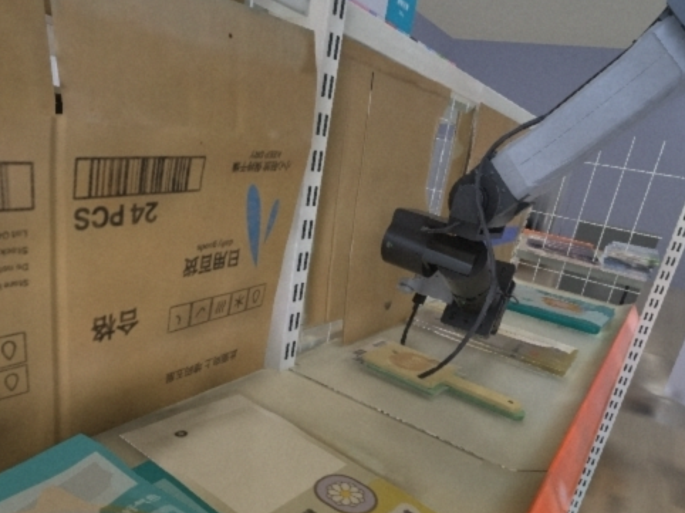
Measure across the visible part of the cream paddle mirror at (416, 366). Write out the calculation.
True size ~ 20.0 cm
Opposite edges: (359, 344), (521, 407)
Size in pixels = sqrt((521 - 359)**2 + (407 - 344)**2) = 174 px
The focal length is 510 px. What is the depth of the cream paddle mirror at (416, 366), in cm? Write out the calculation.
Depth = focal length * true size / size in pixels = 510 * 20.0 / 174 = 58.6 cm
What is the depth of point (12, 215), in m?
0.271
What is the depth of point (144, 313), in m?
0.375
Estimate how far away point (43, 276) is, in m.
0.300
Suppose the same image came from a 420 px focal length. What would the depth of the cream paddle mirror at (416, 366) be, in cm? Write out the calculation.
Depth = focal length * true size / size in pixels = 420 * 20.0 / 174 = 48.3 cm
